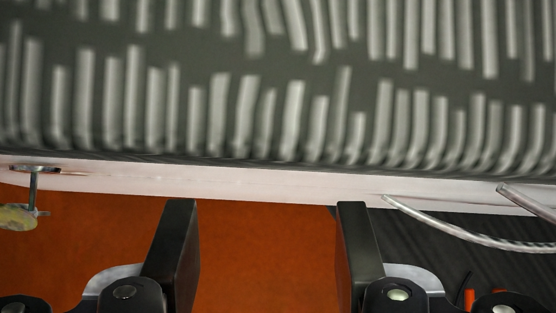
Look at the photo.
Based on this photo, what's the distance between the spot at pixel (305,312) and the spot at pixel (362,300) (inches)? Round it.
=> 25
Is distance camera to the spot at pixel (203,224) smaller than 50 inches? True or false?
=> true
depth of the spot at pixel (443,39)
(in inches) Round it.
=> 6
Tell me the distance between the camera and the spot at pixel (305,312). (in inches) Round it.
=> 29
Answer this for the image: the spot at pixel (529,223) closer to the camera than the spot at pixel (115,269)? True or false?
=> false
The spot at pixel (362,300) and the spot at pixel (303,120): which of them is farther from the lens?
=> spot at pixel (303,120)
